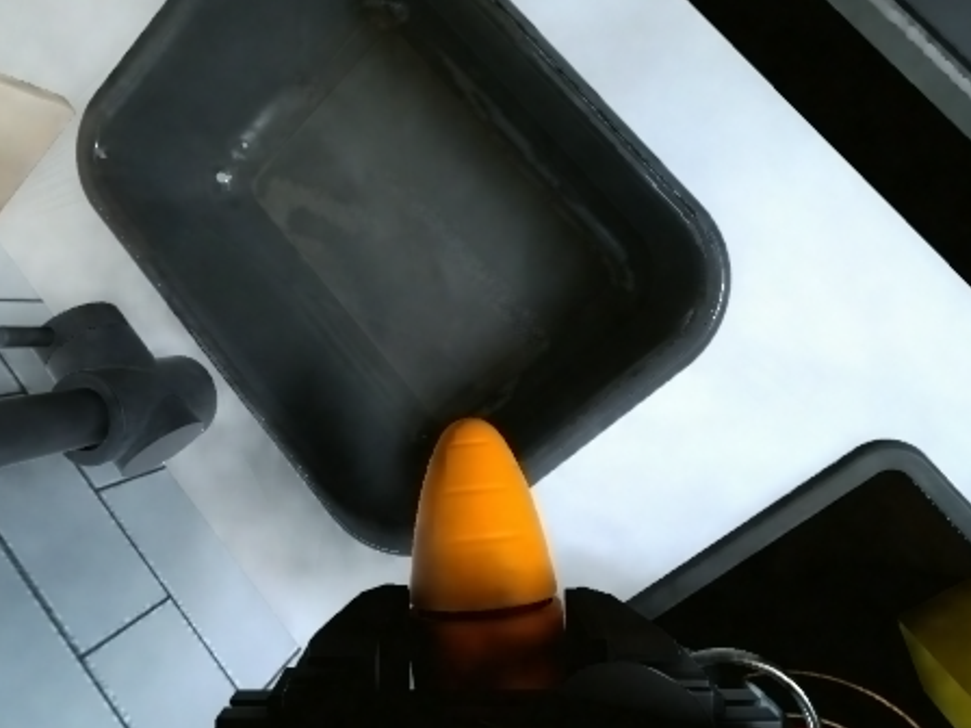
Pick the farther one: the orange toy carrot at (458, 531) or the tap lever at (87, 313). The tap lever.
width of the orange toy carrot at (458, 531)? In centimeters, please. 3.0 cm.
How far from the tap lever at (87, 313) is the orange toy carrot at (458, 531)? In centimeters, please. 17.2 cm.
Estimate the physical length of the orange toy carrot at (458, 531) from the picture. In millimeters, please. 46 mm.
